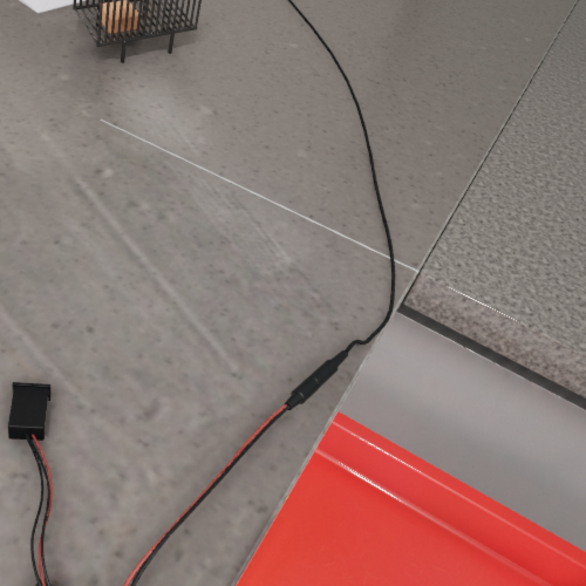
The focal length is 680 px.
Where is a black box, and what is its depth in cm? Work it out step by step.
Position in the image: (33, 421)
Endpoints: (10, 410), (46, 413)
Size in pixels = √((46 - 10)² + (413 - 410)²) = 36 px
Actual size ≈ 1.9 cm
Depth = focal length · actual size / size in pixels = 680 · 1.9 / 36 = 35.9 cm
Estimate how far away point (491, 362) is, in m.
0.575
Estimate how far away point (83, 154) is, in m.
0.558
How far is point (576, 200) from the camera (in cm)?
65.3
